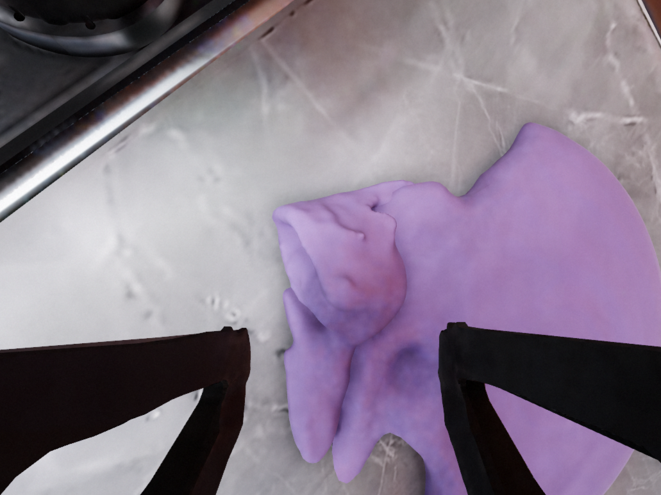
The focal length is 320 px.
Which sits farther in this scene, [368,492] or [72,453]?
[368,492]

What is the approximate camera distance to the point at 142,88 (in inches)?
4.90

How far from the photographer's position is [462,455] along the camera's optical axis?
6.6 centimetres

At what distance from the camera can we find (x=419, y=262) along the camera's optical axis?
0.126 metres

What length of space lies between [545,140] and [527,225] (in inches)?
2.02

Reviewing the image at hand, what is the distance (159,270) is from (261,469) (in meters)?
0.095

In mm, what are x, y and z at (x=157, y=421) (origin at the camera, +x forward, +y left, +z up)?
(130, 67, -68)

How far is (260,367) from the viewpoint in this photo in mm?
138

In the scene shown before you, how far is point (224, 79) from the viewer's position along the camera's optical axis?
0.422 feet

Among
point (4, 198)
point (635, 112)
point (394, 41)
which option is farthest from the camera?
point (635, 112)

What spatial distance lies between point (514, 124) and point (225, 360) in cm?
17.6

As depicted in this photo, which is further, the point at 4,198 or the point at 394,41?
the point at 394,41

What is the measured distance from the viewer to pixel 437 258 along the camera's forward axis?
0.126 metres

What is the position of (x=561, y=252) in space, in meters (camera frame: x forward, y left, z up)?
(0.134, -0.104, -0.002)

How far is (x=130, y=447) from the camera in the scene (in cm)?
12.9

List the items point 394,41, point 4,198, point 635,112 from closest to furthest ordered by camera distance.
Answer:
1. point 4,198
2. point 394,41
3. point 635,112

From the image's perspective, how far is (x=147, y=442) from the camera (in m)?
0.130

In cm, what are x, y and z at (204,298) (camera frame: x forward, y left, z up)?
(13.1, 5.0, -2.0)

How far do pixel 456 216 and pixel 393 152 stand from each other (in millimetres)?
43

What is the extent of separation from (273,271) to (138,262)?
0.166 feet

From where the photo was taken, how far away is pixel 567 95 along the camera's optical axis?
0.553 feet

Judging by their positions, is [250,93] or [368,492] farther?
[368,492]

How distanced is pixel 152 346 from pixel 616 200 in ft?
0.681
